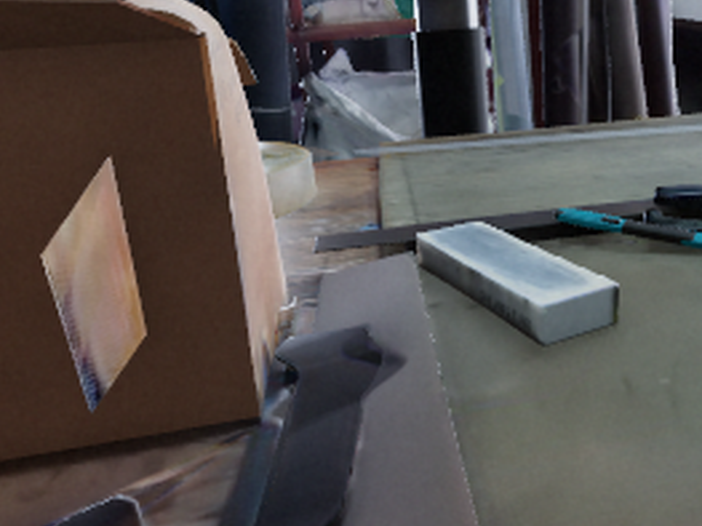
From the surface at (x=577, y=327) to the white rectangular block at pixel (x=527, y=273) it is 6 cm.
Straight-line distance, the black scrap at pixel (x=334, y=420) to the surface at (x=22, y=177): 19 cm.
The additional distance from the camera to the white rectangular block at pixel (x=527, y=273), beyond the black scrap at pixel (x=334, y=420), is 8 cm.
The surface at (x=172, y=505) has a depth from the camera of 33 cm.
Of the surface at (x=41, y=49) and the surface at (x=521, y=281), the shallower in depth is the surface at (x=41, y=49).
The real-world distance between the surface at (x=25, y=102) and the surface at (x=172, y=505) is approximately 20 cm.
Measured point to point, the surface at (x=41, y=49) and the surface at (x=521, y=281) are 28 cm apart.
